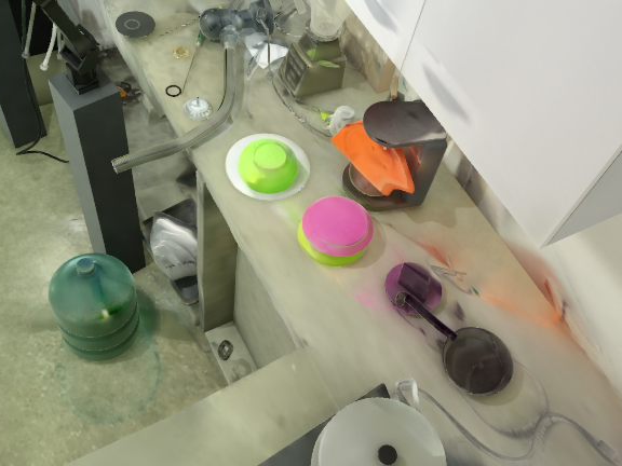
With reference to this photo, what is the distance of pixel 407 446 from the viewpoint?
128.7 cm

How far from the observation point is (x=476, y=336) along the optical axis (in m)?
1.645

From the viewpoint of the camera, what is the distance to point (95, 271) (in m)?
2.229

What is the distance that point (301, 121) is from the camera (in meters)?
1.890

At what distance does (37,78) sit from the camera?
10.533 feet

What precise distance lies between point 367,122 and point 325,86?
41.7 centimetres

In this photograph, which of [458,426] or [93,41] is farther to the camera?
[93,41]

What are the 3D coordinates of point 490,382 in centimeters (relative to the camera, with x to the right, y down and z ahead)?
(41.5, 34.5, 159.4)

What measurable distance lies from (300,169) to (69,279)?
0.897 meters

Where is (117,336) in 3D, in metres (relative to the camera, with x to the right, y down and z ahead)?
(-0.654, 0.348, 2.383)

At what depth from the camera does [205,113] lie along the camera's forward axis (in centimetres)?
192.2

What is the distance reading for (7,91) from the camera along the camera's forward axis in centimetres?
272.9

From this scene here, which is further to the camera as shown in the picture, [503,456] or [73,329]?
[73,329]

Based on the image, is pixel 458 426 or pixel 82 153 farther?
pixel 82 153

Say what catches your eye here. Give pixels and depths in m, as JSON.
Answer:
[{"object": "green water jug", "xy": [104, 331], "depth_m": 2.310}, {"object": "dark round utensil", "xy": [478, 361], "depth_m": 1.619}, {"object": "white plate", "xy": [302, 159], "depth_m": 1.877}, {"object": "pink round dish", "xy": [336, 227], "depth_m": 1.699}]

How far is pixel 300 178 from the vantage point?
1.840 metres

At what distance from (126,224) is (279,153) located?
0.880 metres

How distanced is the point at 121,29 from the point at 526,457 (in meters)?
1.585
